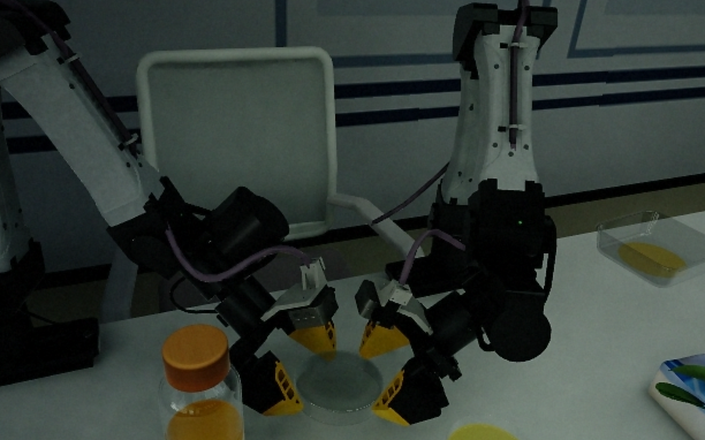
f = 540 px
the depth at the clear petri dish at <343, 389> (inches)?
About 23.6 inches
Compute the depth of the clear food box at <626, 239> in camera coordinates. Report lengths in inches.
About 40.6 inches
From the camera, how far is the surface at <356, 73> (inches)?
About 80.4 inches
